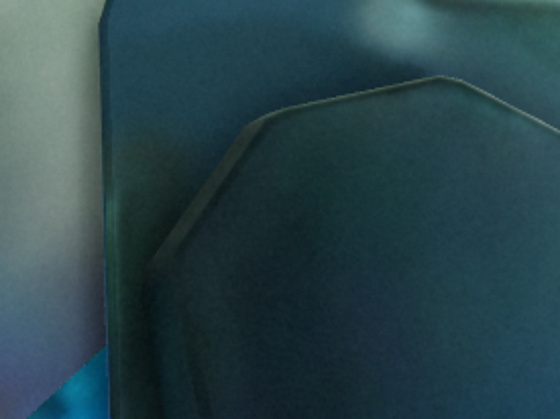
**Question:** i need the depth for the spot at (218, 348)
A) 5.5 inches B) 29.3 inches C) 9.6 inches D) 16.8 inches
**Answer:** C) 9.6 inches

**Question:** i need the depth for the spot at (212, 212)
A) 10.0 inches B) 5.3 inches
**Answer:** A) 10.0 inches

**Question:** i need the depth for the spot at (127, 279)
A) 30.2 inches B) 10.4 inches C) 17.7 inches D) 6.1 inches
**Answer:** B) 10.4 inches

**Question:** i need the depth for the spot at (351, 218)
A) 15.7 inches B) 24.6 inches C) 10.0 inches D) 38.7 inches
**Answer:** C) 10.0 inches

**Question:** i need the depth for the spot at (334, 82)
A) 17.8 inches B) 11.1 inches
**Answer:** B) 11.1 inches

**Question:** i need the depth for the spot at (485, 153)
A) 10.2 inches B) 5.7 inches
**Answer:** A) 10.2 inches

